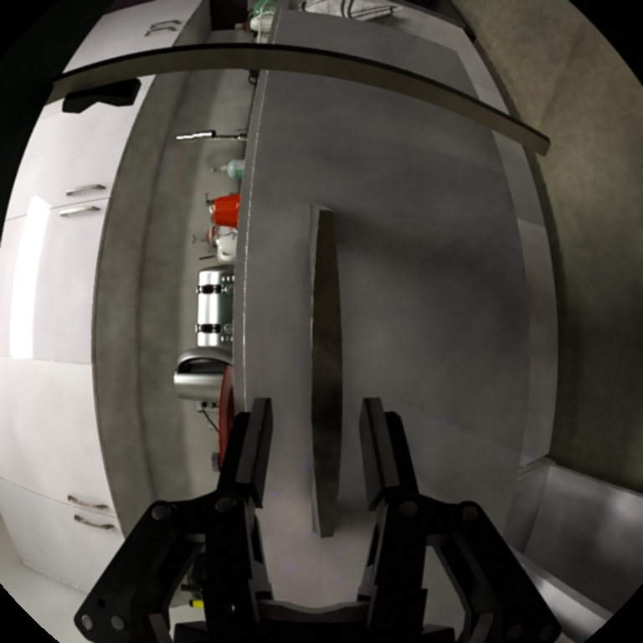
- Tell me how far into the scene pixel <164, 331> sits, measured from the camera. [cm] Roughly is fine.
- Roughly 100 cm from the viewpoint.
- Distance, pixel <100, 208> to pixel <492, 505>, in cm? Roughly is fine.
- Around 109 cm, point to point.
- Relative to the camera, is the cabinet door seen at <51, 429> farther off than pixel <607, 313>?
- Yes.
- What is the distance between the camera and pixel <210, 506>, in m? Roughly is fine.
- Its depth is about 0.06 m.
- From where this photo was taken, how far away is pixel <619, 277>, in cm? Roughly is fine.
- It's about 46 cm away.
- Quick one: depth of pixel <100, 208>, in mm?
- It's 664 mm away.
